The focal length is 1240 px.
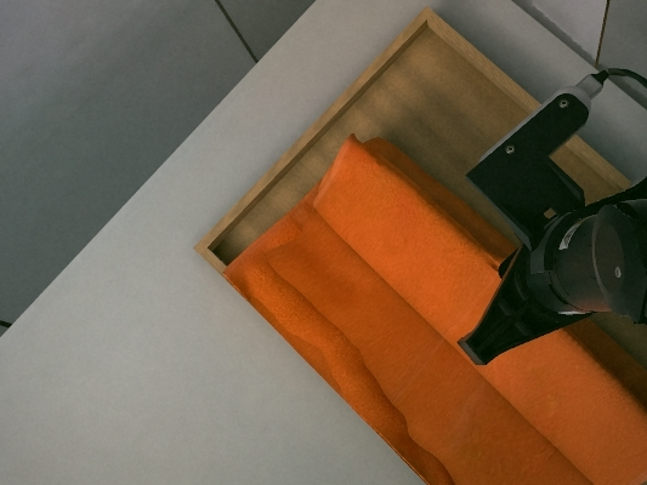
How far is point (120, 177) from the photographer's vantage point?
1318 millimetres

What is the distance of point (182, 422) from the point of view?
988mm

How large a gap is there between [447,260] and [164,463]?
0.934ft

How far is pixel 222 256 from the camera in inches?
39.33

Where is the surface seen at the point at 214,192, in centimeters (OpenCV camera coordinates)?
(-9.0, -4.2, 101.8)

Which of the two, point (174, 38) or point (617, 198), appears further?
point (174, 38)

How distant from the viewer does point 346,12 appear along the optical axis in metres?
1.03

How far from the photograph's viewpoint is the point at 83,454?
99.6cm

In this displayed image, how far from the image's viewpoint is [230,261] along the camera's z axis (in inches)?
39.27

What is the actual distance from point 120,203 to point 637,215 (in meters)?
0.84

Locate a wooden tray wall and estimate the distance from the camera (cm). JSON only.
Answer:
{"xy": [221, 228], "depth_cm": 98.6}

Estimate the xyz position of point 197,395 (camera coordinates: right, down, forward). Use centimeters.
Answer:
(-10.1, 12.3, 99.0)

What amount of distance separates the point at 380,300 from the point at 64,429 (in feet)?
0.92

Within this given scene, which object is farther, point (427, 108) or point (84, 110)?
point (84, 110)

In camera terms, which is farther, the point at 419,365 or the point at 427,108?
the point at 427,108

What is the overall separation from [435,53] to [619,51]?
0.15 meters

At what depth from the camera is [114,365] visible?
1.00m

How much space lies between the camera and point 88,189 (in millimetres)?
1283
